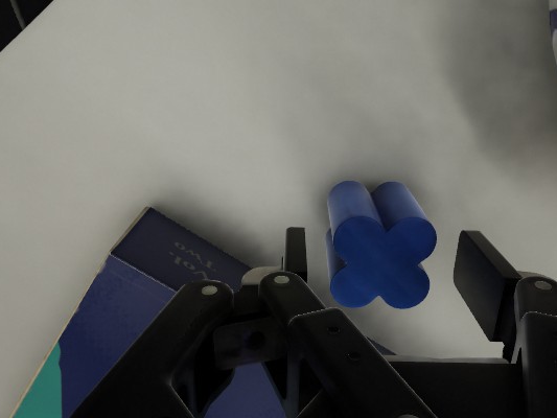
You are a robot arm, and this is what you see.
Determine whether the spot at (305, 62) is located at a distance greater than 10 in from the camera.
no
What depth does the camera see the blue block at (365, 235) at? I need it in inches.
6.1 in
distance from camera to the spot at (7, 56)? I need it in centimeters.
17.9 cm
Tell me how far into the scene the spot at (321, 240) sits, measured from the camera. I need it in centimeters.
20.1 cm
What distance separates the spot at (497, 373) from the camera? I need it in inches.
3.6 in
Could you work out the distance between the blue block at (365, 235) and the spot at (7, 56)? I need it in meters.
0.152 m
